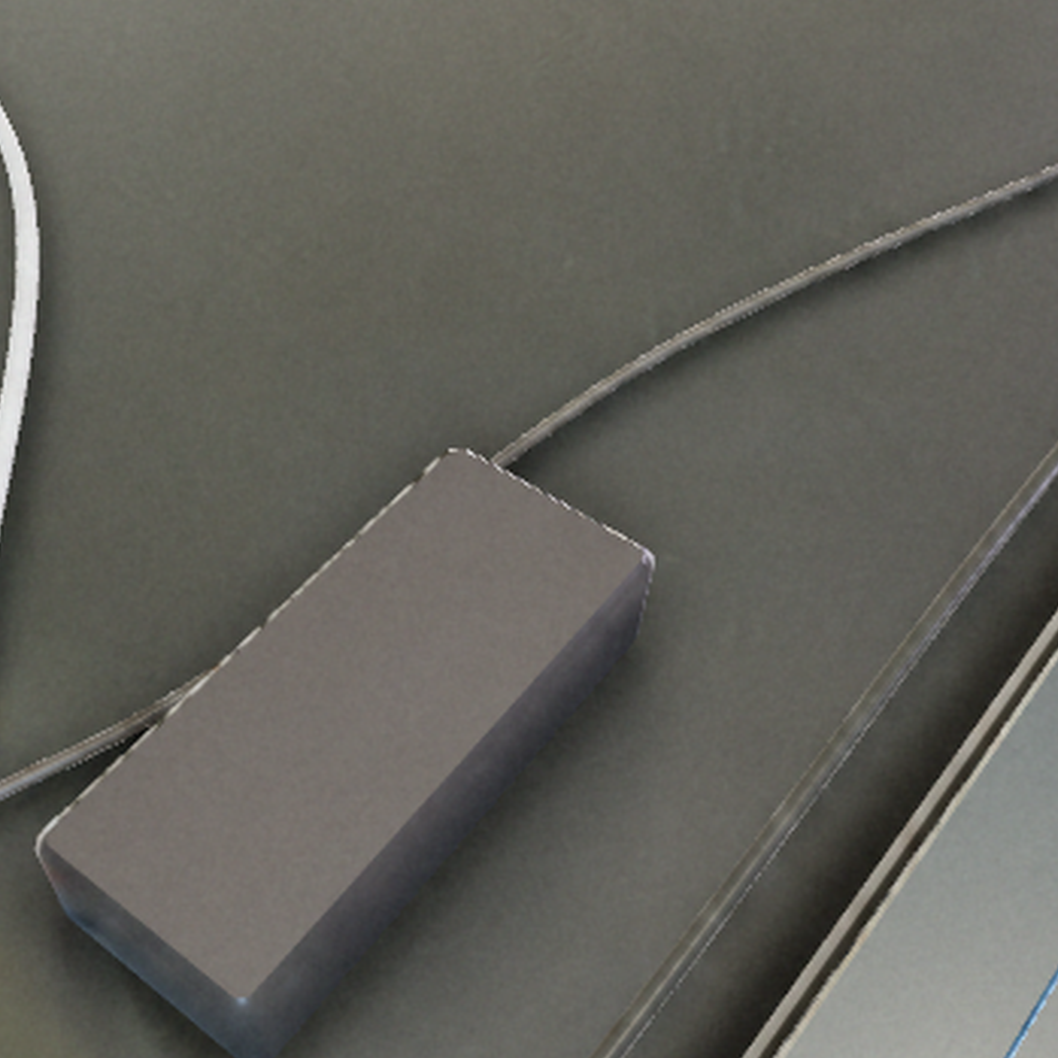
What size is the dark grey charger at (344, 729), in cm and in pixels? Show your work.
Actual span ≈ 10.7 cm
Opposite edges: (134, 972), (548, 494)
Span in the image = √((548 - 134)² + (972 - 494)²) = 632 px
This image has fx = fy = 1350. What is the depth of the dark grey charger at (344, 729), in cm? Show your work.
Depth = focal length × actual span / span in the image = 1350 × 10.7 / 632 = 22.9 cm
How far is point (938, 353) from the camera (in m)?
0.292
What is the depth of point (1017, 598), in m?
0.253
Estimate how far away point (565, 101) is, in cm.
34.9
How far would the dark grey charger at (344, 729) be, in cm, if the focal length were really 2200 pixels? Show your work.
Depth = focal length × actual span / span in the image = 2200 × 10.7 / 632 = 37.2 cm
